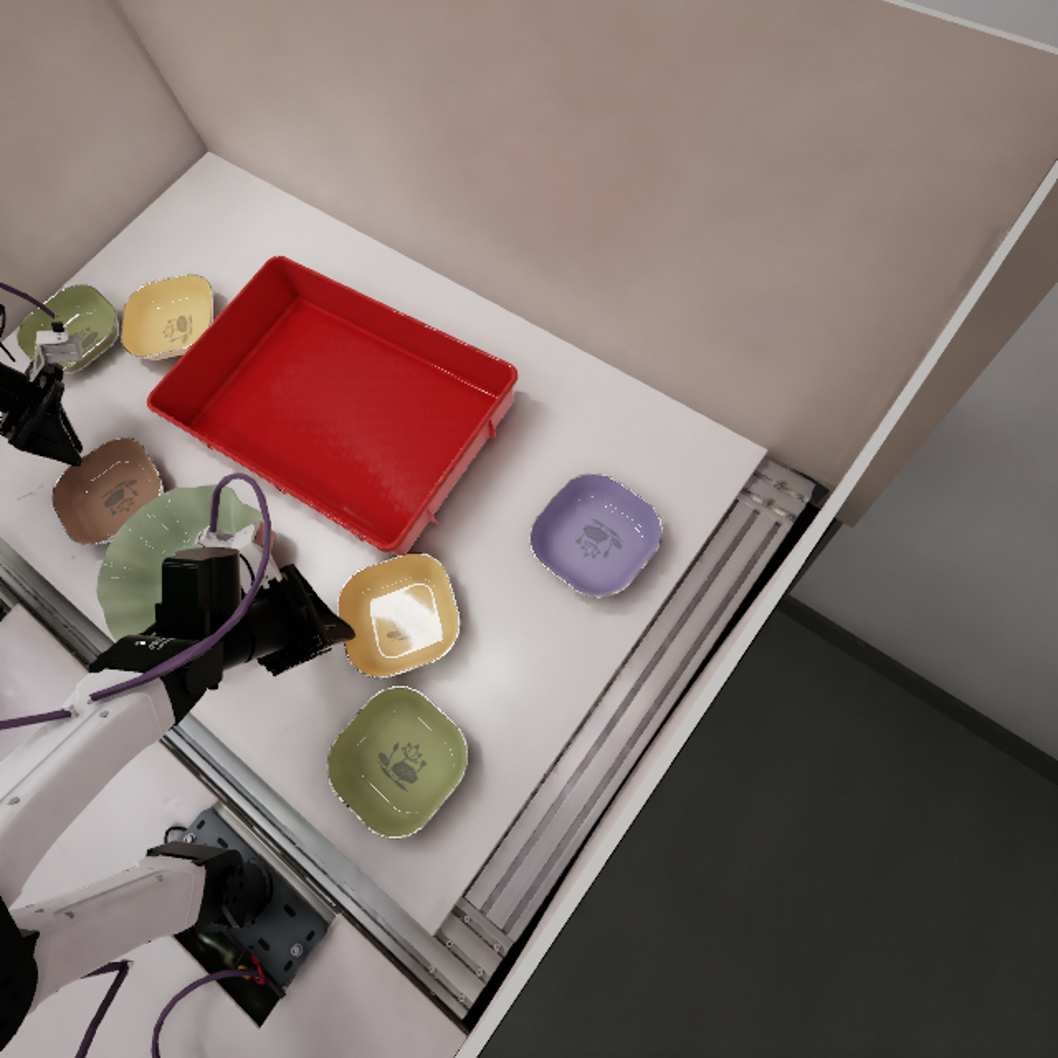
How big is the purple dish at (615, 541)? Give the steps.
Real span ~ 14.2 cm
Opposite edges: (560, 579), (631, 490)
Span in pixels = sqrt((631 - 560)**2 + (579 - 490)**2) = 114 px
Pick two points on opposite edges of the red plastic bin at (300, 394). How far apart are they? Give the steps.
Real span ~ 29.5 cm
Opposite edges: (279, 489), (390, 306)
Span in pixels = sqrt((390 - 279)**2 + (489 - 306)**2) = 214 px
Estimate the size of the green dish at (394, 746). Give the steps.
Real span ~ 14.4 cm
Opposite edges: (349, 809), (445, 714)
Span in pixels = sqrt((445 - 349)**2 + (809 - 714)**2) = 135 px
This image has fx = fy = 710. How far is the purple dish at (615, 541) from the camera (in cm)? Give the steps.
Depth = focal length * real span / span in pixels = 710 * 14.2 / 114 = 88.4 cm
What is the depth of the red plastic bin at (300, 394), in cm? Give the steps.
Depth = focal length * real span / span in pixels = 710 * 29.5 / 214 = 97.9 cm
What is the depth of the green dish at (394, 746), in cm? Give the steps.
Depth = focal length * real span / span in pixels = 710 * 14.4 / 135 = 75.7 cm
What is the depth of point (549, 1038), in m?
1.352
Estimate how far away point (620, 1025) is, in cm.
134.6
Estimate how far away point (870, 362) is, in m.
0.668
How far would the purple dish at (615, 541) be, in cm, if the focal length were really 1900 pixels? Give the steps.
Depth = focal length * real span / span in pixels = 1900 * 14.2 / 114 = 236.7 cm
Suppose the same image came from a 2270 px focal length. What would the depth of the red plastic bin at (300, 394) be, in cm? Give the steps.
Depth = focal length * real span / span in pixels = 2270 * 29.5 / 214 = 312.9 cm
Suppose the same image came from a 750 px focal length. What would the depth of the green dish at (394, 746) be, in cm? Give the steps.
Depth = focal length * real span / span in pixels = 750 * 14.4 / 135 = 80.0 cm
